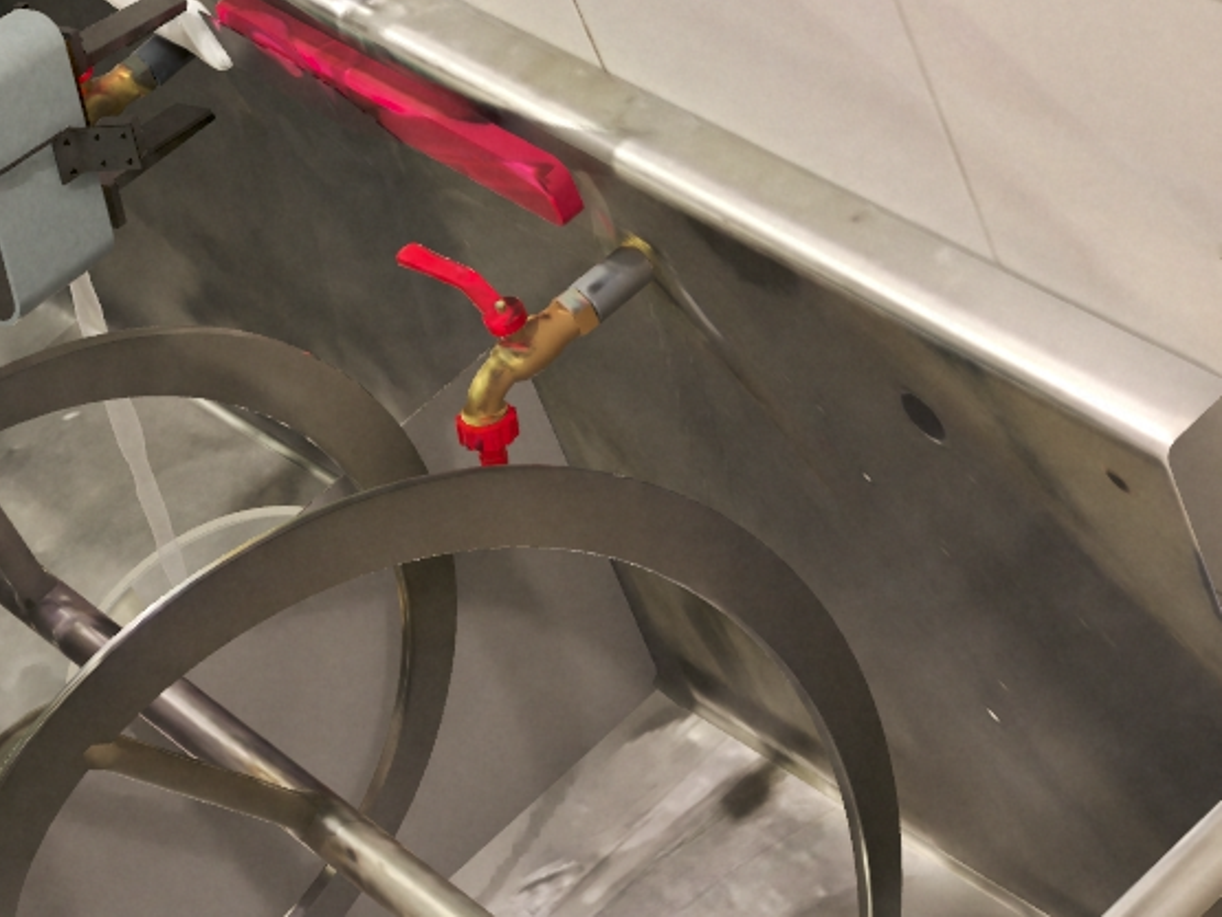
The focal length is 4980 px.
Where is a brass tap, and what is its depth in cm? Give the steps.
Location: (609, 282)
Endpoints: (466, 447), (628, 243)
Apparent span = √((628 − 466)² + (447 − 243)²) = 260 px
Physical span ≈ 14.0 cm
Depth = focal length × physical span / apparent span = 4980 × 14.0 / 260 = 268.2 cm
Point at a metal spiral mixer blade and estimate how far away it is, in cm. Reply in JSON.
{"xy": [170, 361], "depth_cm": 272.2}
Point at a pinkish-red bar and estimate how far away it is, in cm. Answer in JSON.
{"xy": [532, 172], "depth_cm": 265.6}
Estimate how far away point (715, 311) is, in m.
2.631
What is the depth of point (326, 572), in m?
2.492
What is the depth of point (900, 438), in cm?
254.9
